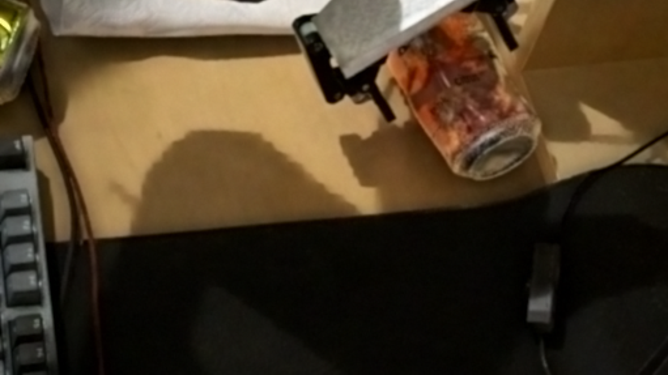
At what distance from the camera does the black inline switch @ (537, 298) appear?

Approximately 1.40m.

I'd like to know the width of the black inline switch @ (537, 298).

It measures about 0.02m.

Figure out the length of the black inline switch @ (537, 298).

Looks like 0.06m.

